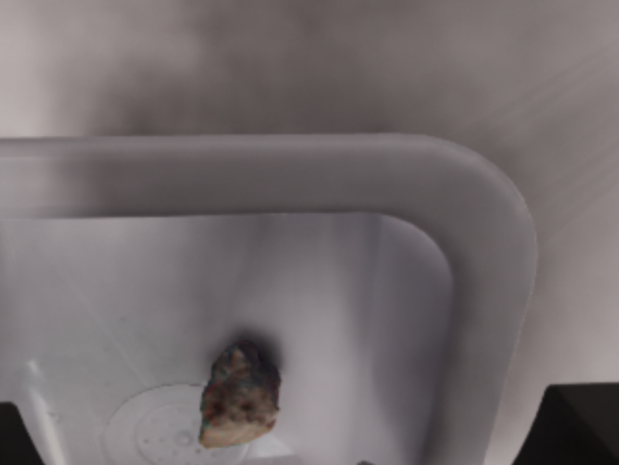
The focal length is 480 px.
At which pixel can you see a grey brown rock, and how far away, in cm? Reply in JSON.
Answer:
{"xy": [241, 389], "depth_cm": 17.4}

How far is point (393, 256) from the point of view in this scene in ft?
0.49

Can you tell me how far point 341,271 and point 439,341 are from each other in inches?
2.28

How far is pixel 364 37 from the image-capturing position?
0.272ft

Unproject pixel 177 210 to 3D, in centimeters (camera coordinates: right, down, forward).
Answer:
(-2.6, -0.5, 9.1)

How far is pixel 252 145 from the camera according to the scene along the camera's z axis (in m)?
0.09

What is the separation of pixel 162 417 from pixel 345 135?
163mm

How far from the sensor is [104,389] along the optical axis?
0.634ft

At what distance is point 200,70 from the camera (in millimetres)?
81

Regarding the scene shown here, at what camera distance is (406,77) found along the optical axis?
0.289ft

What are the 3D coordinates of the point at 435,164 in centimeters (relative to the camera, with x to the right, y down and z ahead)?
(2.3, -1.4, 9.4)

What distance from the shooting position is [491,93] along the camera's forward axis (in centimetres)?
9.2

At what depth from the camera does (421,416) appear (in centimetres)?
14.0
